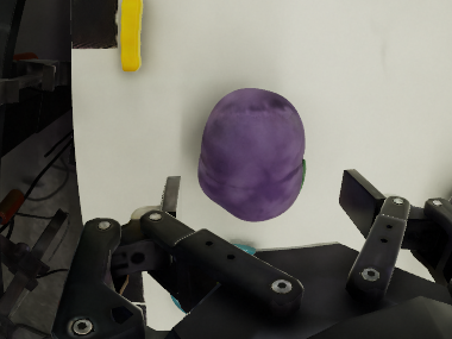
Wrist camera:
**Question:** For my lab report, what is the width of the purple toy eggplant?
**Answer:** Roughly 6.6 cm.

